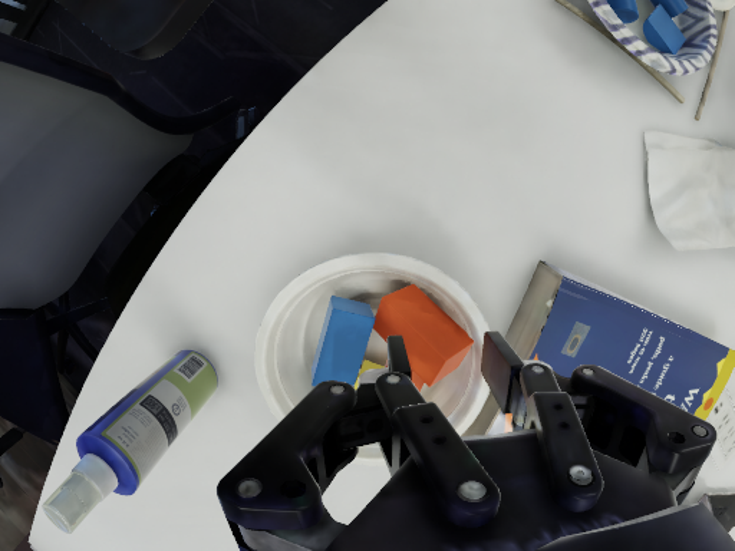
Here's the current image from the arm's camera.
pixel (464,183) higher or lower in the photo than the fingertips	higher
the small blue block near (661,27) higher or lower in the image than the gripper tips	higher
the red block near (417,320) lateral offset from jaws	0.004 m to the left
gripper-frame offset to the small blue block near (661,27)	0.202 m to the right; 0.221 m up; 0.080 m forward
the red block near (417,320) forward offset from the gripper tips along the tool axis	0.063 m
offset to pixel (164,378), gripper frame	0.188 m to the left; 0.062 m down; 0.067 m forward
